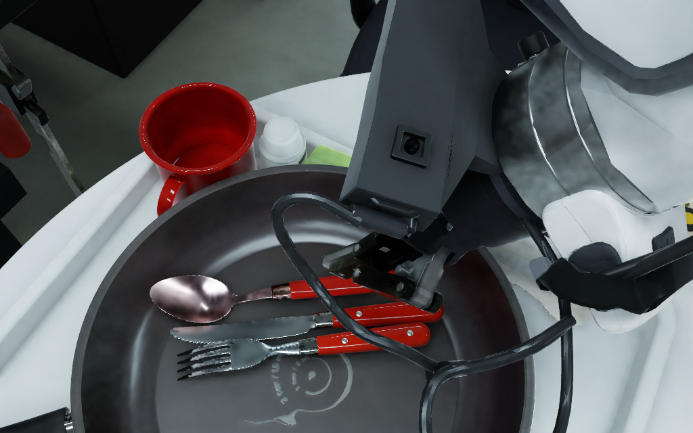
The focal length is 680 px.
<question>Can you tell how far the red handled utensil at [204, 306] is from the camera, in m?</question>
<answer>0.534</answer>
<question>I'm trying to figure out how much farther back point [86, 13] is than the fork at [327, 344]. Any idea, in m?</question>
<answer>0.950</answer>
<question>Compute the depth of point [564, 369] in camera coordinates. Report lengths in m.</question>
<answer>0.304</answer>
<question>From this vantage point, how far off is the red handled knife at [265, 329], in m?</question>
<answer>0.524</answer>
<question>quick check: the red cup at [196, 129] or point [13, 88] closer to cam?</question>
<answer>point [13, 88]</answer>
